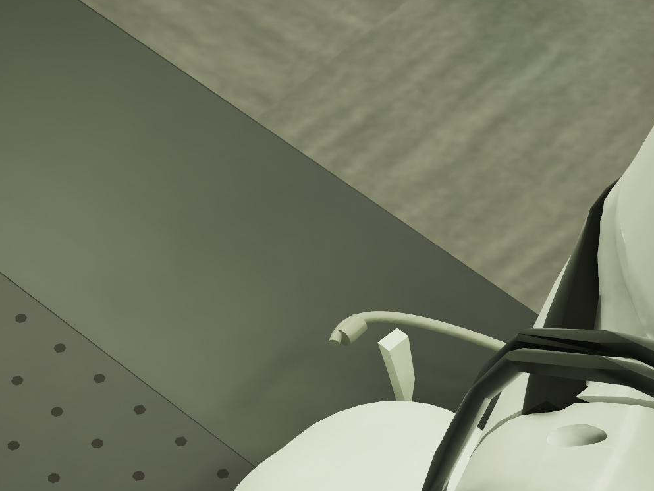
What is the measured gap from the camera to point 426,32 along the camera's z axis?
234.3 cm

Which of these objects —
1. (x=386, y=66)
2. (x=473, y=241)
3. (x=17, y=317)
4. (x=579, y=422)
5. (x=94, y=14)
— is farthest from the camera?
(x=386, y=66)

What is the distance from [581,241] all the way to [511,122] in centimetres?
168.3

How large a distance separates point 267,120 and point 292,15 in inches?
5.55

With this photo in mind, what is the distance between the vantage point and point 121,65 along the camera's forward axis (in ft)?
4.118

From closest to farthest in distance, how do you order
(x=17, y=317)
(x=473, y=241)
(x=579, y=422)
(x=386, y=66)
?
(x=579, y=422) < (x=17, y=317) < (x=473, y=241) < (x=386, y=66)

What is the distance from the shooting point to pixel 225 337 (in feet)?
3.731

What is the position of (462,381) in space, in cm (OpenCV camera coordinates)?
(6.1, 6.1, 112.2)

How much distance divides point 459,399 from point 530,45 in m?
1.251

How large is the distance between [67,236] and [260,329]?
0.352 feet

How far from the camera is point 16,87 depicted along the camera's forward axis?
1244 mm

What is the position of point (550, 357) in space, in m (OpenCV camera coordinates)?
(0.045, 0.023, 0.506)

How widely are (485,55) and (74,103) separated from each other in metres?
1.124

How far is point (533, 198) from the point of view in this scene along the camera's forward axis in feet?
7.218

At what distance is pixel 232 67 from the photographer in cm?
230.9

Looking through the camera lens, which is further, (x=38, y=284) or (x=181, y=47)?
(x=181, y=47)

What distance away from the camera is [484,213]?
2187 millimetres

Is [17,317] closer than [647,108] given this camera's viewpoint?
Yes

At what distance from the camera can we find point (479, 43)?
233.3 cm

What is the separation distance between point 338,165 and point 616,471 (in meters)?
1.671

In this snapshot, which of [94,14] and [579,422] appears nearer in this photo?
[579,422]

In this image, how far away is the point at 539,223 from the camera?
85.82 inches

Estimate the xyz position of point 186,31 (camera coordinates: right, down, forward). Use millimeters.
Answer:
(-131, -200, 2342)
